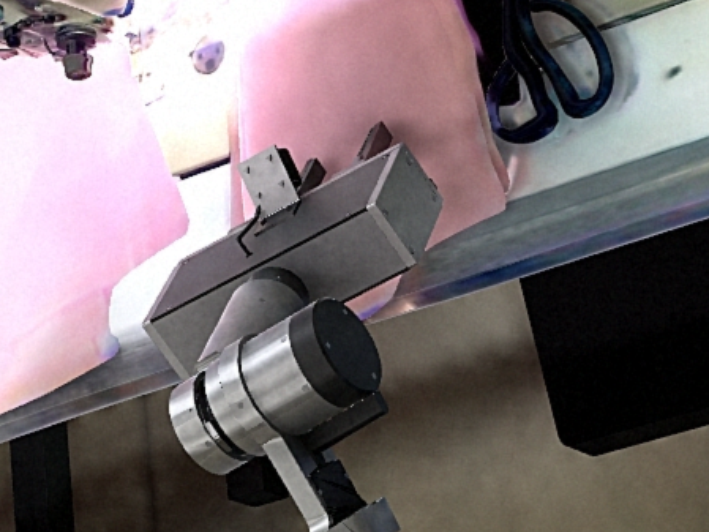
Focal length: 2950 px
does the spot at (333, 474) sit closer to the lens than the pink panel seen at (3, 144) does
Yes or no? Yes
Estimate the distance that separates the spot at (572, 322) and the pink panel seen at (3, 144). Around 0.65 m
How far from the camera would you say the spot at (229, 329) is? Around 1.53 m
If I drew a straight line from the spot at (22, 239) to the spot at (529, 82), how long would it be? Around 0.38 m
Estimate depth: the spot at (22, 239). Around 1.90 m
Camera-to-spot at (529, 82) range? Around 1.70 m
